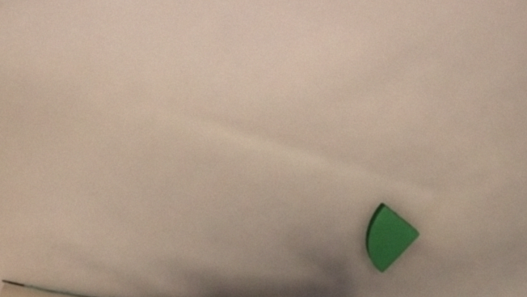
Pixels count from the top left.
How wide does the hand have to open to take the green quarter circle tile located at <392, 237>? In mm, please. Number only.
21
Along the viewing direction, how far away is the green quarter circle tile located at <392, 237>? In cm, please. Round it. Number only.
14
